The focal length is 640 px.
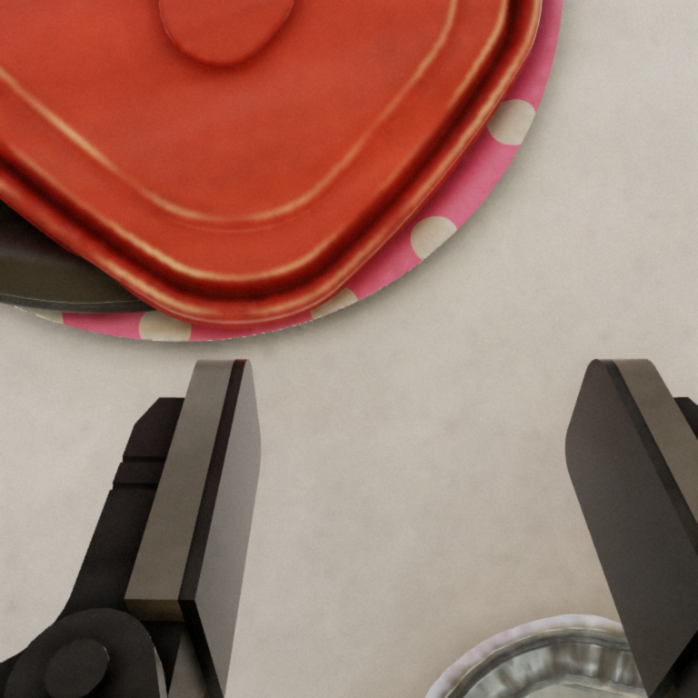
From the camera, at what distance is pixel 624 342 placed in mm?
208

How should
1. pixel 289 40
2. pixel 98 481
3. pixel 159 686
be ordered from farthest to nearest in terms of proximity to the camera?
1. pixel 98 481
2. pixel 289 40
3. pixel 159 686

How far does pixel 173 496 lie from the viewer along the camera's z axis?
6.9 cm

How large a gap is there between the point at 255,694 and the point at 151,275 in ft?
0.419

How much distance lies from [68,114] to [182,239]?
41 mm

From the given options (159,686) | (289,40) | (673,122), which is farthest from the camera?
(673,122)

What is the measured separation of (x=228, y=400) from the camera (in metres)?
0.080

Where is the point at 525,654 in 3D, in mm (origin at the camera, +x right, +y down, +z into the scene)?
(38, 66, 139)

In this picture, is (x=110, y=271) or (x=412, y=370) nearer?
(x=110, y=271)

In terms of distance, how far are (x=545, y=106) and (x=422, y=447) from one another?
0.388 ft

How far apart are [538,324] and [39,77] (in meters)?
0.158

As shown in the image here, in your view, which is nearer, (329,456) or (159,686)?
(159,686)

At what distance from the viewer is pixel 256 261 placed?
174 mm

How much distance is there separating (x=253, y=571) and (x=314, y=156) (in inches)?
4.83

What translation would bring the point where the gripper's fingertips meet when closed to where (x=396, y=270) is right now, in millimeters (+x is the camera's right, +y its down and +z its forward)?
(4, -34, 96)

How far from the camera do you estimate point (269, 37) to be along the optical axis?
6.57 inches

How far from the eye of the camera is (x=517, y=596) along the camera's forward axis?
20.1cm

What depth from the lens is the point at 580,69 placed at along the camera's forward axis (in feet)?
0.695

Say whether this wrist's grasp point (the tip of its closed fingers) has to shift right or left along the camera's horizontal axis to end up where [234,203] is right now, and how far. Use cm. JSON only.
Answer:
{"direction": "left", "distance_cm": 4.0}

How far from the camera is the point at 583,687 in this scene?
197 millimetres

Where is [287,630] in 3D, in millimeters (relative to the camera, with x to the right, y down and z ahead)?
(-19, 85, 194)

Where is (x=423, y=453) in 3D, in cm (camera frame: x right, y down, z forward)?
(2.3, 3.3, 20.1)

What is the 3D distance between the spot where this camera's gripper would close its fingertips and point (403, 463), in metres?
0.111

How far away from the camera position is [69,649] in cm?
5.4

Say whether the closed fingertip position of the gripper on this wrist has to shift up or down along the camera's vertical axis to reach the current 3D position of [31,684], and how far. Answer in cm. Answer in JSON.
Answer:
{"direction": "down", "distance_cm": 1.7}

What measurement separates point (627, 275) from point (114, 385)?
166mm

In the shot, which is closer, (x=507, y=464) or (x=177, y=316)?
(x=177, y=316)
